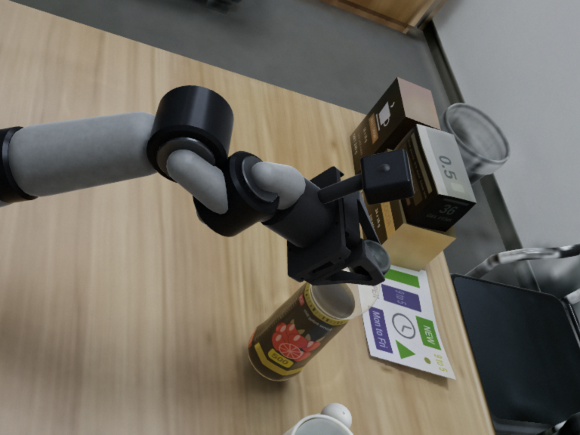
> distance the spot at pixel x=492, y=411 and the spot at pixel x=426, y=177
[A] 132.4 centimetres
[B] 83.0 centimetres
[B]
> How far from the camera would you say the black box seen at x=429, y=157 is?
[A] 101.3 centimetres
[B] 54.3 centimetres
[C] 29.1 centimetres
[A]
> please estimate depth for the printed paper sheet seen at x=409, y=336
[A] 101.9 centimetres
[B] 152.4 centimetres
[A]
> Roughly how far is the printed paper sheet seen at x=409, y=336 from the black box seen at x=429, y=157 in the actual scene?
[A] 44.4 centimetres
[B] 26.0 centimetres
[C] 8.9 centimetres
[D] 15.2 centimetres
[B]
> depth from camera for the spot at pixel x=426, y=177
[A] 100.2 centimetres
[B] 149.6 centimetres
[A]
